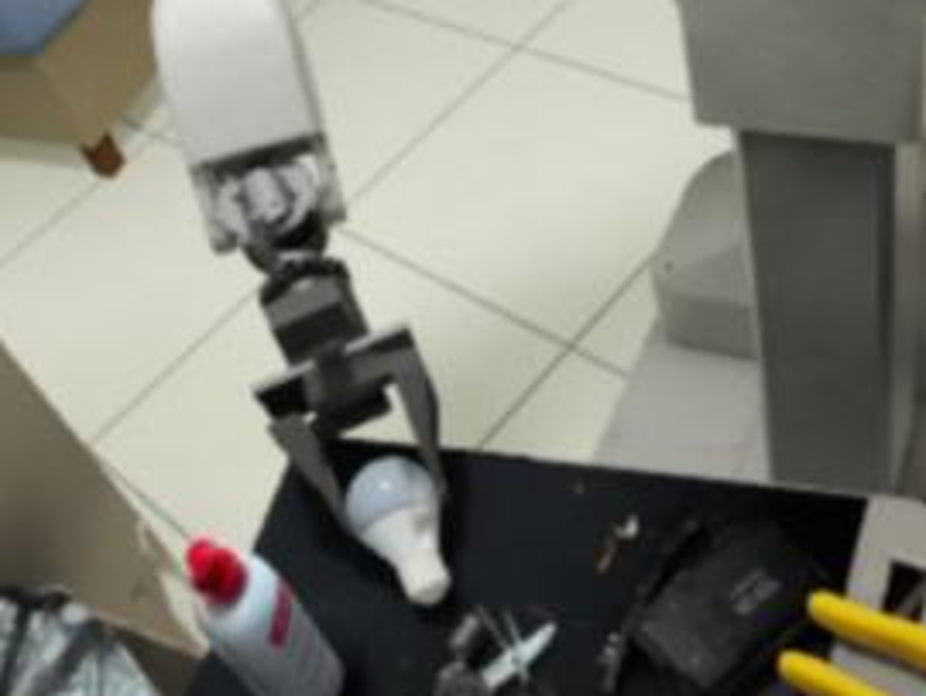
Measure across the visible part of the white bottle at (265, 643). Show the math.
True size ~ 4.6 cm
Edges: (235, 671), (304, 610)
Apparent size = sqrt((304 - 235)**2 + (671 - 610)**2) = 92 px
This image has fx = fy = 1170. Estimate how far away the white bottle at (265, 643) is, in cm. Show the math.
Depth = focal length * true size / apparent size = 1170 * 4.6 / 92 = 58.5 cm
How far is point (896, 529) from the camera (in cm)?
61.8
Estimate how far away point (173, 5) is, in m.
0.76
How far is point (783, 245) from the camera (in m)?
0.98
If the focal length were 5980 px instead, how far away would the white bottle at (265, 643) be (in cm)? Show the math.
Depth = focal length * true size / apparent size = 5980 * 4.6 / 92 = 299.0 cm
